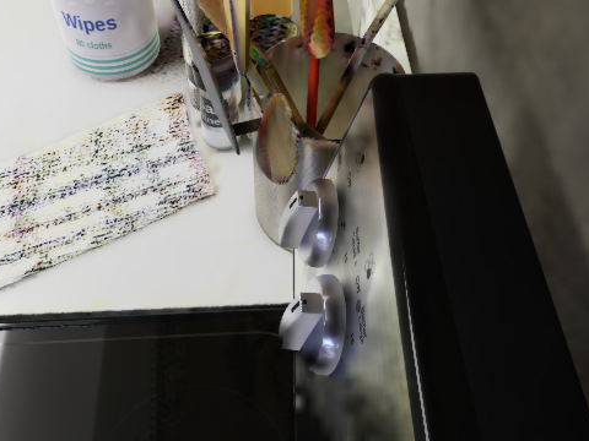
<question>Does the gap between the lens and the red scraper near (318, 11) exceed 40 inches? True or false?</question>
<answer>False.</answer>
<question>How far off is the black spatula near (189, 31) from whoever took this picture? Answer in inches.</question>
<answer>15.1 inches.</answer>
<question>Quick one: how much further out is the white checkered cloth near (63, 191) than the wooden spoon near (277, 143)? Answer in inches.</question>
<answer>9.5 inches.</answer>
<question>how about the wooden spatula near (239, 15), is it farther than 7 inches from the camera
True or false?</question>
<answer>True.</answer>
<question>point (290, 14) or point (153, 375) nearer to camera</question>
<answer>Point (153, 375).</answer>
<question>What depth does the camera see point (130, 257) at? Answer in inches.</question>
<answer>23.9 inches.</answer>
